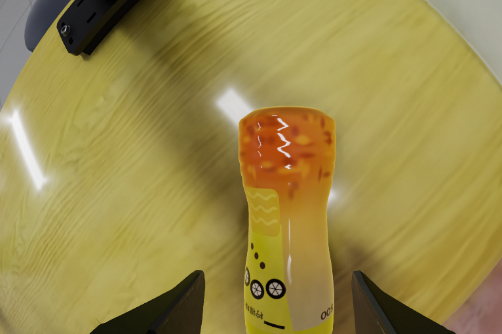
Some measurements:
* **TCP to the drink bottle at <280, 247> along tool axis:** 1.3 cm
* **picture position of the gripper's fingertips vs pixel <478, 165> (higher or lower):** Lower
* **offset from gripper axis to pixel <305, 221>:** Right: 1.5 cm, up: 4.0 cm
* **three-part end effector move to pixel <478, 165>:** Right: 18.9 cm, up: 6.6 cm, forward: 7.2 cm
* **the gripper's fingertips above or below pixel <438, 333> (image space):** Above
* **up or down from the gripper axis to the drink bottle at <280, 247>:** Up
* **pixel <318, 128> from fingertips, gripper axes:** Right: 2.3 cm, up: 9.7 cm, forward: 1.7 cm
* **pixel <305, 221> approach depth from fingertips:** 1.6 cm
